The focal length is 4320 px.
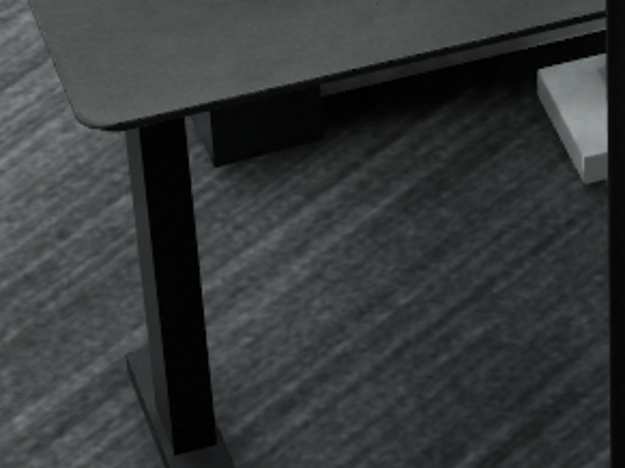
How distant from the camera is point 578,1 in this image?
4.288 metres

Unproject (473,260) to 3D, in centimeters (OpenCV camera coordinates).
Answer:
(19.1, 3.2, 510.8)

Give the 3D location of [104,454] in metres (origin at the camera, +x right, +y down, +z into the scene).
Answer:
(-0.236, 0.250, 4.906)

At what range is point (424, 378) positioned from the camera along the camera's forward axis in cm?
496.7

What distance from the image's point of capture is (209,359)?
197.24 inches

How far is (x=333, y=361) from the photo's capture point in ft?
16.391

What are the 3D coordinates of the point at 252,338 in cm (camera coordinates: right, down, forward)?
(-7.0, 12.1, 503.2)

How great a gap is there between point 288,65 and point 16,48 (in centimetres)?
125.2

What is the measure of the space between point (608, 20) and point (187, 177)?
5.786 ft

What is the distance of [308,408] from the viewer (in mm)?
4942

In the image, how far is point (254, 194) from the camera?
5.215m

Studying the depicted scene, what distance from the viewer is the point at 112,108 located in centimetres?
420.5

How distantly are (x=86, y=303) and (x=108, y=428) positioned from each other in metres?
0.210

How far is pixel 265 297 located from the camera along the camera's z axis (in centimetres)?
508.2

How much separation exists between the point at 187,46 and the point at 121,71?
0.074 metres

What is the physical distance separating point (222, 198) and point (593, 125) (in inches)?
17.98

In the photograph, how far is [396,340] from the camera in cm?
501.7

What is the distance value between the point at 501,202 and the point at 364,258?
188 mm
